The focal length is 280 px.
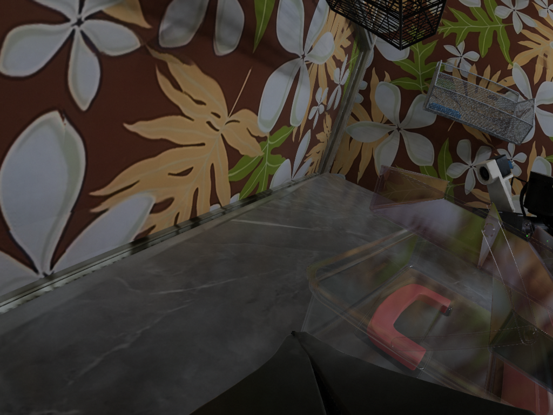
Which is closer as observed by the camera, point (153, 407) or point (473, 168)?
point (153, 407)

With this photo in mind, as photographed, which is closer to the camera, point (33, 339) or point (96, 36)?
point (33, 339)

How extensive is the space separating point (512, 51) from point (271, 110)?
723mm

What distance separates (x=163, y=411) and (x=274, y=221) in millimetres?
255

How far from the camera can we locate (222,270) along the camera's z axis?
21.6 cm

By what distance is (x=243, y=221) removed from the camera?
0.309m

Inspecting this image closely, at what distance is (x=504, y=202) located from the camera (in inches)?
12.48

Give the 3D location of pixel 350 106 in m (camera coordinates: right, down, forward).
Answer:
(0.199, -0.272, 0.715)

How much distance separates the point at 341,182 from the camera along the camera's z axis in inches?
26.52

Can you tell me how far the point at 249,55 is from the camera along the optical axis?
0.892 feet

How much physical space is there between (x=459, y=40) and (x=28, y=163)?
889mm

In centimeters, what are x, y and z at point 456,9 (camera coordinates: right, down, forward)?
(50.1, -55.0, 53.9)

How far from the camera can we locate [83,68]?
12.6 cm

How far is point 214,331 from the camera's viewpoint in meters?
0.156

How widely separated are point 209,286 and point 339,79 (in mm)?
582

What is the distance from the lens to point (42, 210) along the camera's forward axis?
0.138m

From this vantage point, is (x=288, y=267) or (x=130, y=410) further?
(x=288, y=267)
